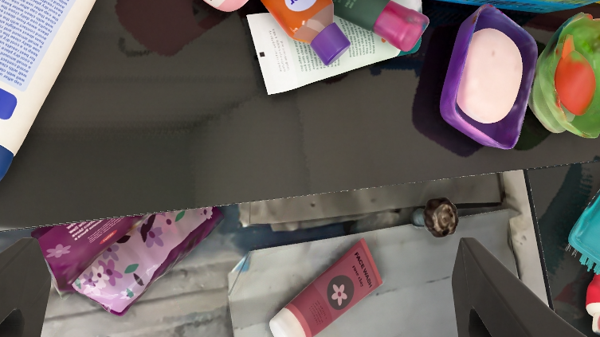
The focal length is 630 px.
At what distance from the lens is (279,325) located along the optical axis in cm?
70.9

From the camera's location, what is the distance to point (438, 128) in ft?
1.75

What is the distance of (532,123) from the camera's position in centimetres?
59.6

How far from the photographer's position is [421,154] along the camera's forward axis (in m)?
0.52

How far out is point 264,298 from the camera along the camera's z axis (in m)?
0.74

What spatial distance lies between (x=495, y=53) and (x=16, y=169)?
1.255 feet

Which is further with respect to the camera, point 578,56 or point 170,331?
point 170,331

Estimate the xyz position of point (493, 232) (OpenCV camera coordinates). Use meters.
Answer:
(0.287, 0.094, 0.934)

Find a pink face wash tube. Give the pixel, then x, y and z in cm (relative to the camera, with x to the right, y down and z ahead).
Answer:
(350, 278), at (6.1, 13.4, 76.9)

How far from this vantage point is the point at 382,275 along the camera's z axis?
825 mm

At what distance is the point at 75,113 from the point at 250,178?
12.3 cm

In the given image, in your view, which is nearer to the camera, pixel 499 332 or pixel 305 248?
pixel 499 332

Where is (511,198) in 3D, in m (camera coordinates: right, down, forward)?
(0.320, 0.046, 0.953)

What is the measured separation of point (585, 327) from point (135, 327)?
0.46 meters

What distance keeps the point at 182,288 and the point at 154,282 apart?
0.03 metres

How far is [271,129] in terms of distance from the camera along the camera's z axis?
451 mm

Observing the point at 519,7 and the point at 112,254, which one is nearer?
the point at 519,7

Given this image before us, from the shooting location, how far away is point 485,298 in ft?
0.38
